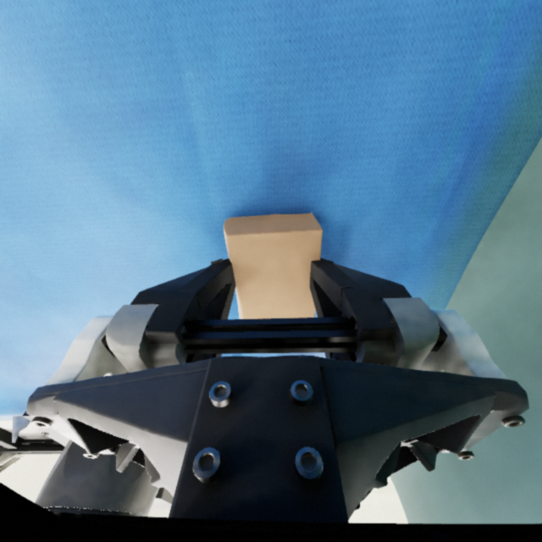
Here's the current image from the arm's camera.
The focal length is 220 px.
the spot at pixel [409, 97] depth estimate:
0.113 m
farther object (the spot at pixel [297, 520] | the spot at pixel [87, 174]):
The spot at pixel [87, 174]
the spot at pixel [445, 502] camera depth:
0.242 m
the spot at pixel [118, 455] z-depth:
0.082 m
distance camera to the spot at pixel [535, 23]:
0.098 m
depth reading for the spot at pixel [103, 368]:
0.085 m
